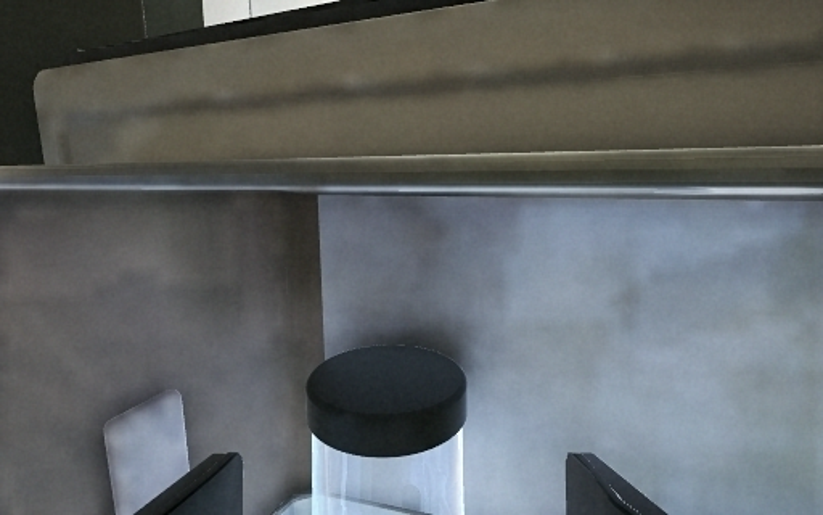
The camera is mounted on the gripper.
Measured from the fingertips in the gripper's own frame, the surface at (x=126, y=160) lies 7.8 centimetres to the left, 8.3 centimetres up and 1.0 centimetres forward.
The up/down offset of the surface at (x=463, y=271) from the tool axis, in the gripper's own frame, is 5.4 centimetres up.
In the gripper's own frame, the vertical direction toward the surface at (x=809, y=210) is up.
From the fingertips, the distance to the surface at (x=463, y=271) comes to 7.4 centimetres.
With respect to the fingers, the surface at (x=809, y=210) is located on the right.
